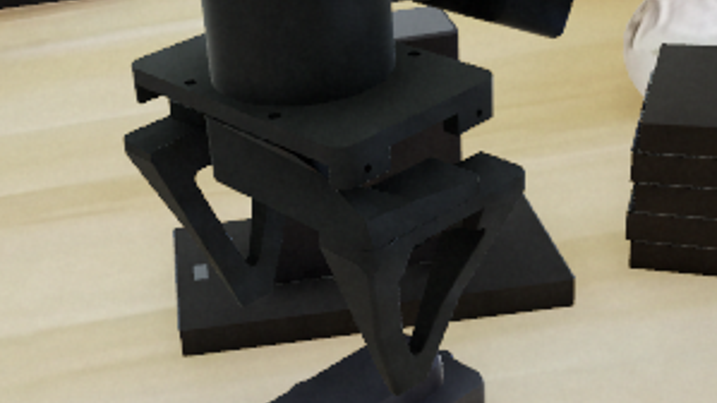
### closer one? the spot at (459, 277) / the spot at (274, 250)
the spot at (459, 277)

### Figure out whether the spot at (672, 195) or the spot at (291, 109) is nearer the camera.
the spot at (291, 109)

### I'm checking: the spot at (689, 183) further than 37 centimeters from the camera? (Y/N)
Y

### Where along the depth axis is the spot at (408, 351), counting from the camera?
38.8 centimeters

### At what distance from the camera does the spot at (250, 315) appear?
50.7 centimeters

### How far apart are the spot at (672, 195) and the spot at (689, 183) in real space, point to point?
0.9 centimeters

